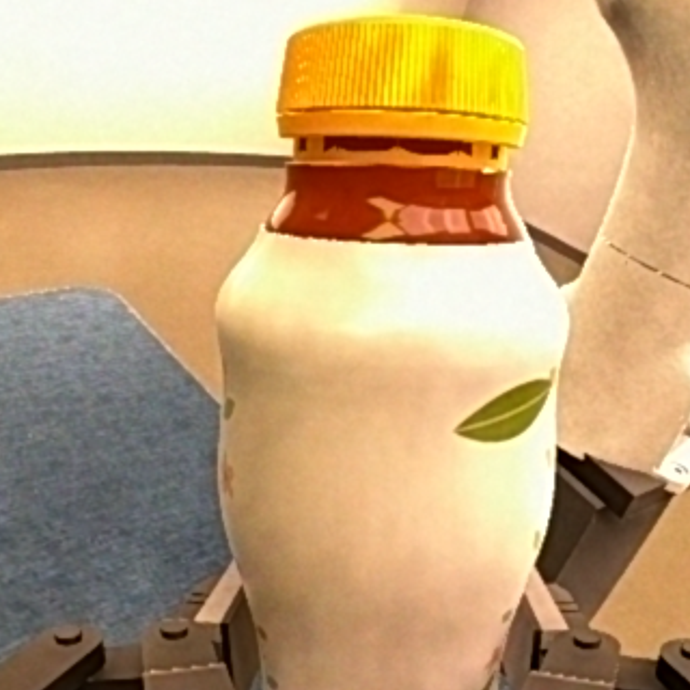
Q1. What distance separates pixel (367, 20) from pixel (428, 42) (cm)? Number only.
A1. 0.9

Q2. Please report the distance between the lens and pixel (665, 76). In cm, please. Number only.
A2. 35.3

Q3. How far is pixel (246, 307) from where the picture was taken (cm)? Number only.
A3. 9.3

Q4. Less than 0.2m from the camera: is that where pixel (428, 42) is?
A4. yes

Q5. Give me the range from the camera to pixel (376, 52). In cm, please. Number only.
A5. 8.2

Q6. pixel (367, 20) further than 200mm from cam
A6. no

